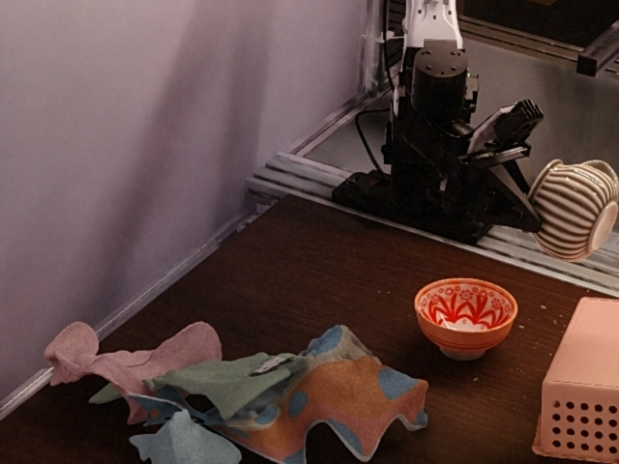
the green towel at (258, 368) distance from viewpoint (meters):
2.52
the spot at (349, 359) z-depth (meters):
2.56
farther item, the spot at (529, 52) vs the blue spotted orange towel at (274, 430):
spot at (529, 52)
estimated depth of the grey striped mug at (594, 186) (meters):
2.53
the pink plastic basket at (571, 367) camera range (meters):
2.54
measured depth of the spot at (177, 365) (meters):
2.66
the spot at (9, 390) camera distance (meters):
2.73
